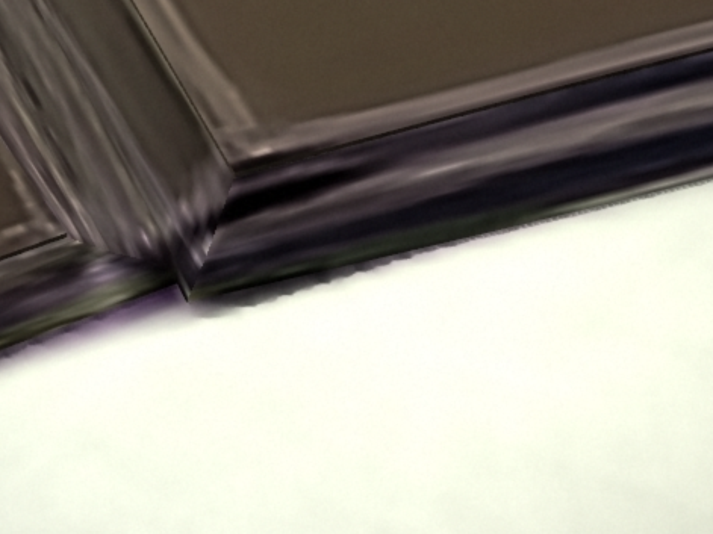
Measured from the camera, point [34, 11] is 295 mm away.
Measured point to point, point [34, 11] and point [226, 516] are 91 mm apart.
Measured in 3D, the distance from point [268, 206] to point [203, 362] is 23 mm.
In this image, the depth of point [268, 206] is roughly 263 mm.
